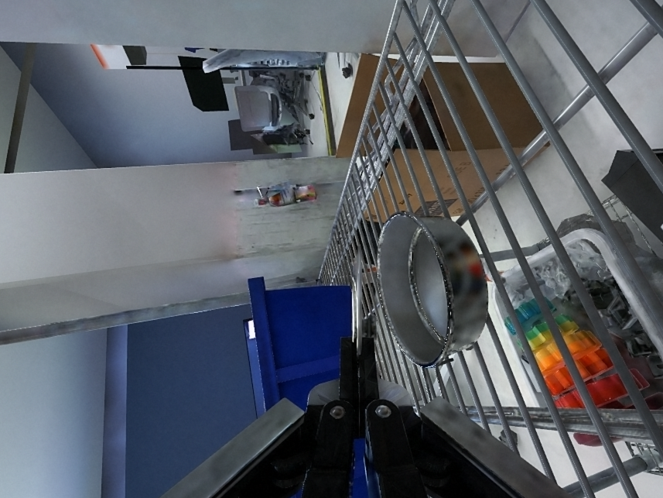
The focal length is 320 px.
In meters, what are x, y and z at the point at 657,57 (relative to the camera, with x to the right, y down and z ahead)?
(0.669, -0.389, 0.627)

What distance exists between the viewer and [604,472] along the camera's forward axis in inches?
22.95

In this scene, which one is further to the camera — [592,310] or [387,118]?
[387,118]

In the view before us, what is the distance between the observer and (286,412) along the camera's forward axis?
10.1cm

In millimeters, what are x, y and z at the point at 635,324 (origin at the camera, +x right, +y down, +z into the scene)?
(511, 127, 494)

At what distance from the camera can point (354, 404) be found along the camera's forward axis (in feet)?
0.368

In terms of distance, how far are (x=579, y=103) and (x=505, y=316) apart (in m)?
0.766

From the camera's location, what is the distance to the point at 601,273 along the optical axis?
0.539m

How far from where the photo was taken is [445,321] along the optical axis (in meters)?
0.209

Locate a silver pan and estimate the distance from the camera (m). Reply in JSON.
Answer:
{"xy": [428, 276], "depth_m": 0.224}

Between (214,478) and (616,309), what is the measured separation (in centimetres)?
67.6

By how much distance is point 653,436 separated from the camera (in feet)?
0.312

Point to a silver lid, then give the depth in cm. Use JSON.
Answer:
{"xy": [367, 326], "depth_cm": 17.7}

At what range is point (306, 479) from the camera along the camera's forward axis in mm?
81

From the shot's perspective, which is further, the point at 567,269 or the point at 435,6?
the point at 435,6

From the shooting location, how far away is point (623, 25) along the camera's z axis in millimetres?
683

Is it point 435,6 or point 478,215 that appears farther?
point 478,215

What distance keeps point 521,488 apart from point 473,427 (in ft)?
0.061

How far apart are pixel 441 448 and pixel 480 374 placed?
4.712ft
